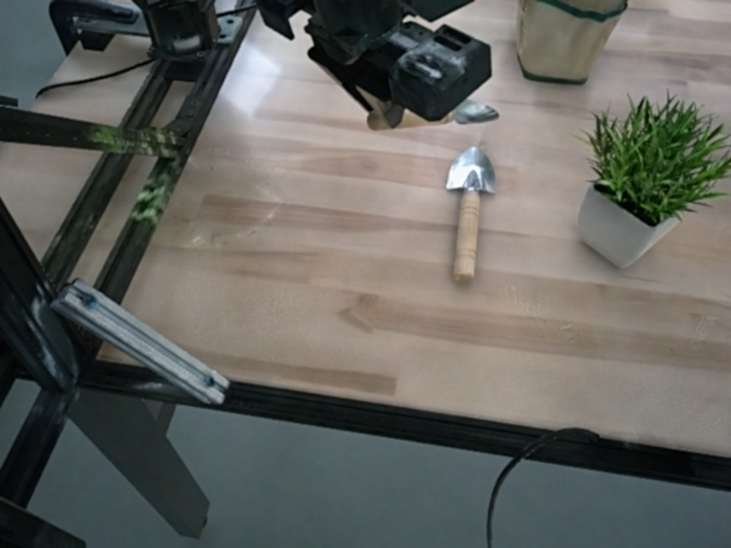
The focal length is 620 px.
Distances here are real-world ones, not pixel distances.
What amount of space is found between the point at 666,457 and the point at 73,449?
125.1 cm

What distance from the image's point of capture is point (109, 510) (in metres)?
1.263

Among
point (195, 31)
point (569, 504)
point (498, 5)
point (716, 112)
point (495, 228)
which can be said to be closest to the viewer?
point (495, 228)

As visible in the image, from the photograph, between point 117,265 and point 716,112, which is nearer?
point 117,265

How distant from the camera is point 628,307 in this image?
0.526 meters

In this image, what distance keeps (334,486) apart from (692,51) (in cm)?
101.5

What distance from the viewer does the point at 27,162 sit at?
61.7 cm

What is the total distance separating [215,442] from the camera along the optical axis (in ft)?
4.431

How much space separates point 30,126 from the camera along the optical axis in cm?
38.0

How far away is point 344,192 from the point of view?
1.968 ft

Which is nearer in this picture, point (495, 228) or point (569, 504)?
point (495, 228)

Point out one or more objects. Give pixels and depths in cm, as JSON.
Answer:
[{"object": "trowel", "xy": [468, 168], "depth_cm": 60.8}, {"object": "green potted plant", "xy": [641, 217], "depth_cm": 50.4}]

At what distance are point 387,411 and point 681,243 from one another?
32.0 centimetres

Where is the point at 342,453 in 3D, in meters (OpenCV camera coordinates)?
(-0.051, 0.390, 1.340)

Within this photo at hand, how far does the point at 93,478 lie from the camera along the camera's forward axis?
130.1 cm

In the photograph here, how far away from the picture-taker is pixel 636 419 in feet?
1.533

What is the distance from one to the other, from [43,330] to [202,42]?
1.210ft

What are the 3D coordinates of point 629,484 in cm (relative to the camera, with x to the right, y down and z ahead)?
(56.0, 44.7, 131.0)
